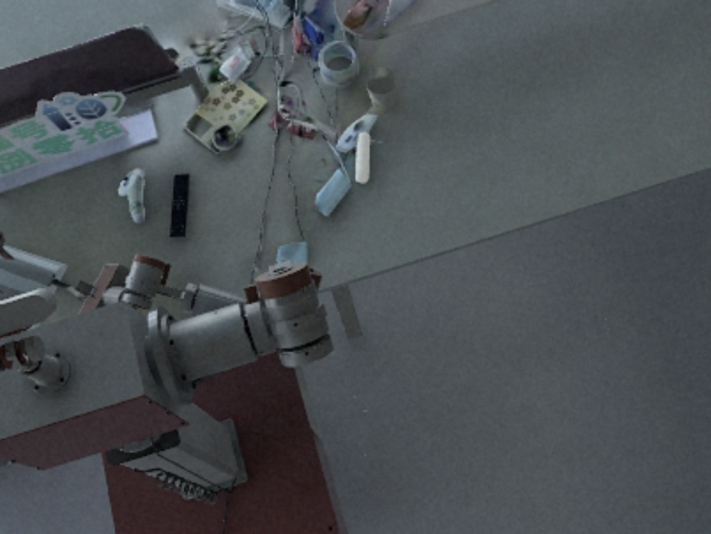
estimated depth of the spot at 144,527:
2.26 meters
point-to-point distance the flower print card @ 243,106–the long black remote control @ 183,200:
0.30 meters
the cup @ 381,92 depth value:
2.16 meters
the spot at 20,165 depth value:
2.14 meters
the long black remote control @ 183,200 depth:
2.09 meters
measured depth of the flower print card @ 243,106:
2.18 meters
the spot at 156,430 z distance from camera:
1.53 meters
